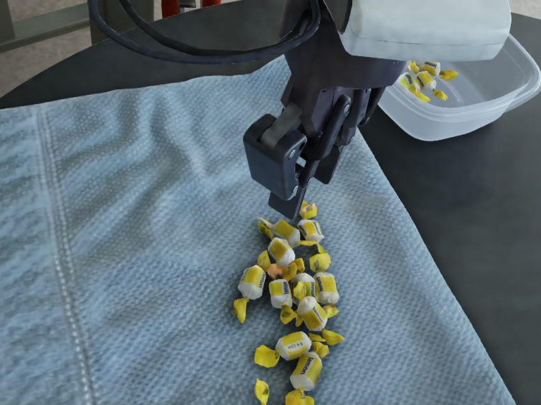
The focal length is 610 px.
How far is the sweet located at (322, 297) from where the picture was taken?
about 44.7 cm
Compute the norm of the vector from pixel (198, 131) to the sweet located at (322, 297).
about 19.4 cm
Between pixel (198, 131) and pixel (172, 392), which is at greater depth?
pixel (198, 131)
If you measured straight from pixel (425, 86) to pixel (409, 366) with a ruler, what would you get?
about 30.8 cm
